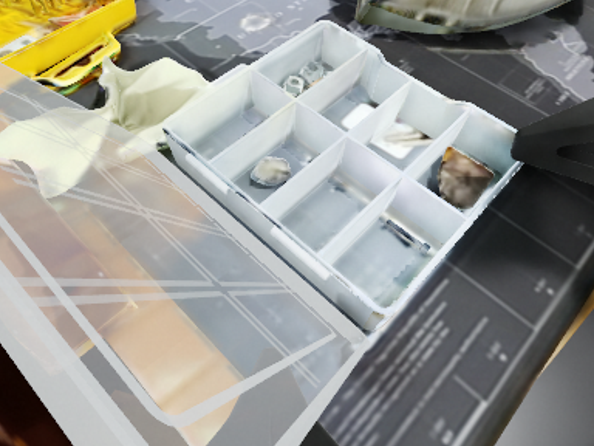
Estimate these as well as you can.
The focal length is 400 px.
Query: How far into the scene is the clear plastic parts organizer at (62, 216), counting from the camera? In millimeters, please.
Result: 71 mm.
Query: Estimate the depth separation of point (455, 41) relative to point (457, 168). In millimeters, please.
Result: 67 mm.
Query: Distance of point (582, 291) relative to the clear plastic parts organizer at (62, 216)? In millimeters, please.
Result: 195 mm.
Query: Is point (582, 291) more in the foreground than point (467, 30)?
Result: Yes.
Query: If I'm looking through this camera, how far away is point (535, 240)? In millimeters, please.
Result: 182 mm.
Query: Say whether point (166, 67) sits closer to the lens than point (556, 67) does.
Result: Yes.
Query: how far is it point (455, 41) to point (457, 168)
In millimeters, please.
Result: 113 mm.
